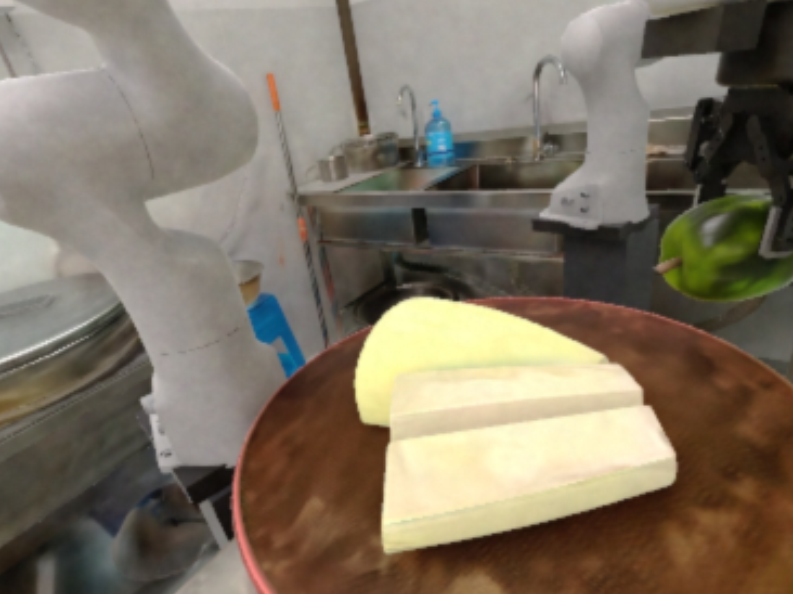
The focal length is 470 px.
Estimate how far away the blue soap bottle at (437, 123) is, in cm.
188.7
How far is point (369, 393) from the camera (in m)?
0.426
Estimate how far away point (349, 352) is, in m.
0.575
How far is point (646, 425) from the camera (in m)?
0.313
